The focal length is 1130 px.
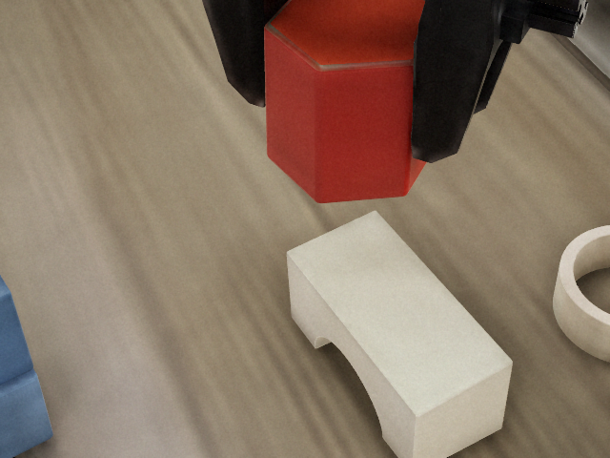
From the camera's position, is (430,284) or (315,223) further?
(315,223)

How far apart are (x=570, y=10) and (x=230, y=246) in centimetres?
14.3

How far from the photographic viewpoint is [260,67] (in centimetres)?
26.7

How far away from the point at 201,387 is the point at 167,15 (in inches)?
6.96

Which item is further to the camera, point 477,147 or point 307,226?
point 477,147

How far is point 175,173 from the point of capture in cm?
36.3

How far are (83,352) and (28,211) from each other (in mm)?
62

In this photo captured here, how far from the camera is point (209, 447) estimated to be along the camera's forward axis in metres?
0.289

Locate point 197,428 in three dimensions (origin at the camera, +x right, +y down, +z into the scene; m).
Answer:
(-0.028, 0.052, 0.293)

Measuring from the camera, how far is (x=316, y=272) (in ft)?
0.964

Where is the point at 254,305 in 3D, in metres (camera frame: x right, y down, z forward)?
(-0.015, 0.022, 0.322)

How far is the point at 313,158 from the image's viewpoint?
26.2 cm

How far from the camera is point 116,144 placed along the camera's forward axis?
0.374 meters

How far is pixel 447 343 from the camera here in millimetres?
276

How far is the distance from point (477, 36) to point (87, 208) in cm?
16.4

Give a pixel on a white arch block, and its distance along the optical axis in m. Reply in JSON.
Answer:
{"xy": [431, 346], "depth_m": 0.275}

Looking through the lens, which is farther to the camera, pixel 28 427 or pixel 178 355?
pixel 178 355

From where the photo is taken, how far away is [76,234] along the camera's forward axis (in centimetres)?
34.5
